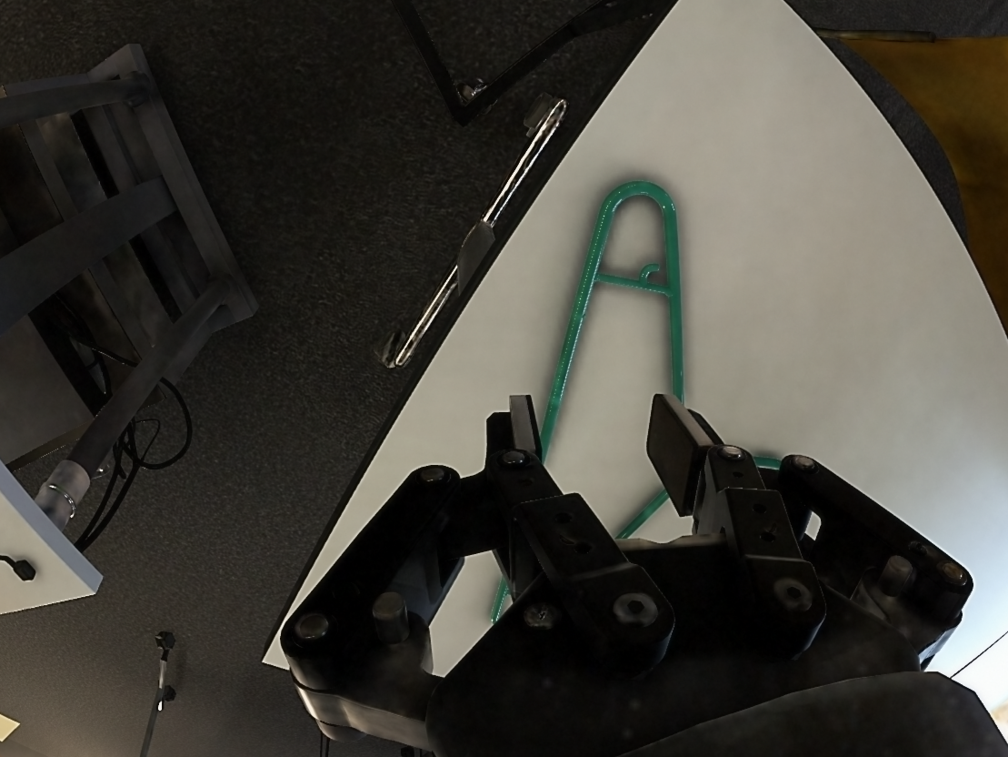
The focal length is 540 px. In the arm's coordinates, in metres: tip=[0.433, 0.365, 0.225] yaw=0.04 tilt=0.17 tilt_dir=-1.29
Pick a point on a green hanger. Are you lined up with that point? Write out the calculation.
Green hanger: pixel (583, 290)
Spot straight below the gripper: (524, 255)
Offset right in the picture ≈ 0.034 m
Offset up in the picture ≈ -0.019 m
Picture right, in the arm's axes = (cos(yaw), sin(yaw)) = (cos(0.04), sin(0.04)) = (0.999, 0.040)
Picture up, in the arm's axes = (-sin(yaw), cos(yaw)) = (-0.040, 0.999)
Move = offset right × picture right + offset up × picture up = 0.034 × (0.999, 0.040) + (-0.019) × (-0.040, 0.999) = (0.035, -0.018) m
New position = tip + move = (0.433, 0.365) + (0.035, -0.018) = (0.468, 0.347) m
Length of the move = √(0.035² + (-0.018)²) = 0.039 m
Lined up (within 0.02 m)? 0.039 ≥ 0.02, so no
